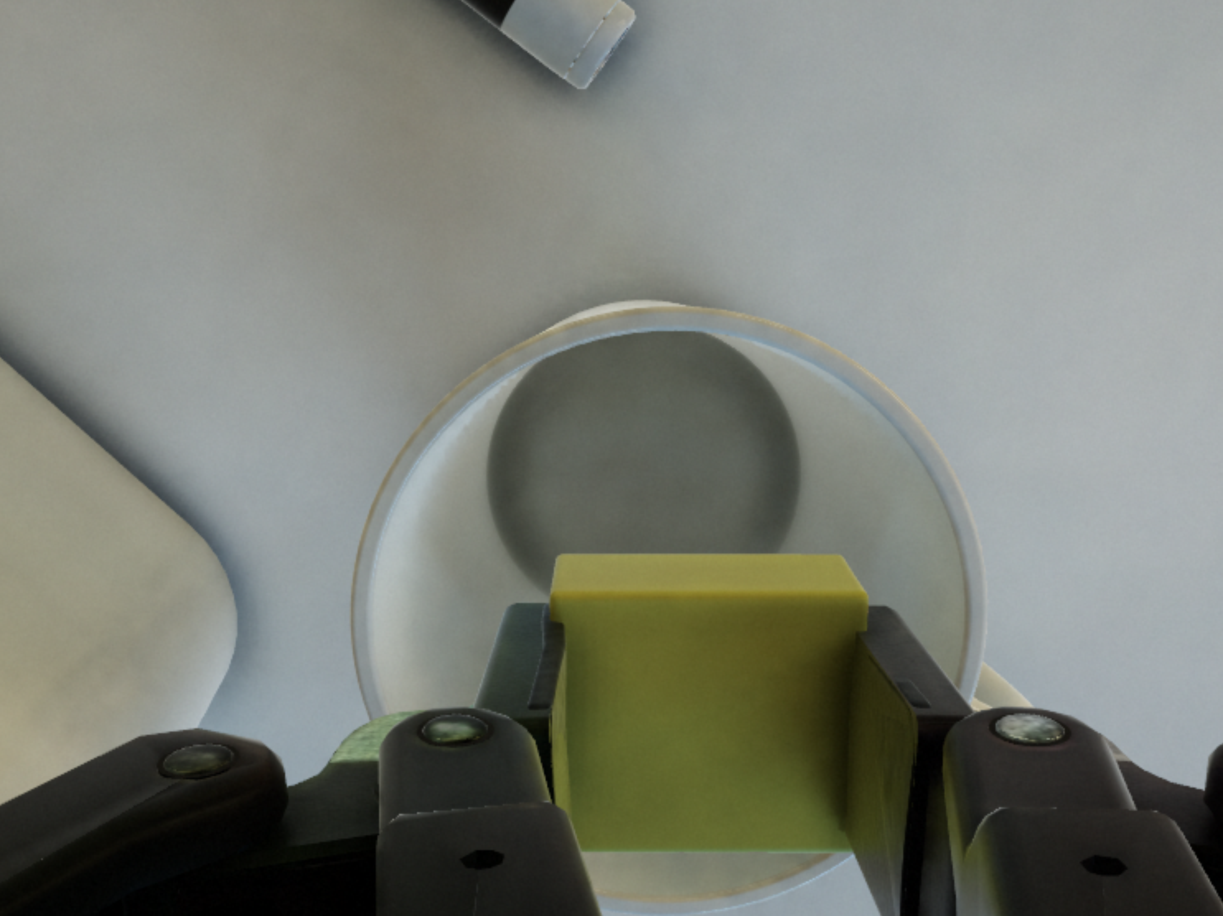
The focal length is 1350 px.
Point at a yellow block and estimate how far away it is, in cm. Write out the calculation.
Pixel: (730, 641)
Edge pixels: (708, 553), (708, 851)
Span in the image = 851 - 553 = 298 px
Actual span: about 3.1 cm
Distance from the camera = focal length * actual span / span in the image = 1350 * 3.1 / 298 = 14.0 cm
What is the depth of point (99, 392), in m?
0.274
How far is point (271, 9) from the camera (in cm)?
25.9
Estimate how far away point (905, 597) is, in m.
0.200
